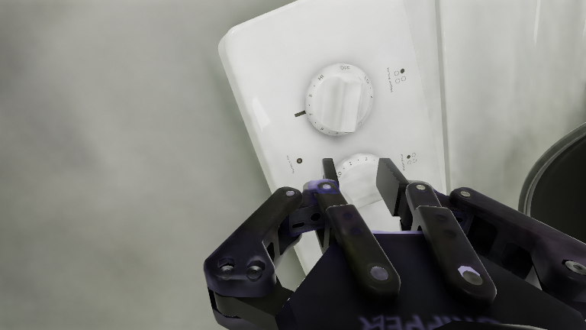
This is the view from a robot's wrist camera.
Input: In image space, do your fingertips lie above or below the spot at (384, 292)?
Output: above
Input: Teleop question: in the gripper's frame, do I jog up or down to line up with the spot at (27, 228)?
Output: down
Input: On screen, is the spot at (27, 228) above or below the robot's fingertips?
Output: below
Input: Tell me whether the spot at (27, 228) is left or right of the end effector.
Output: left
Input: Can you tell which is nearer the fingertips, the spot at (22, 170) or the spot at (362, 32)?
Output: the spot at (362, 32)
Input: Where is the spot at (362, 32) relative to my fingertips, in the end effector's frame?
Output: 0.5 cm to the right, 8.5 cm up, 4.4 cm forward
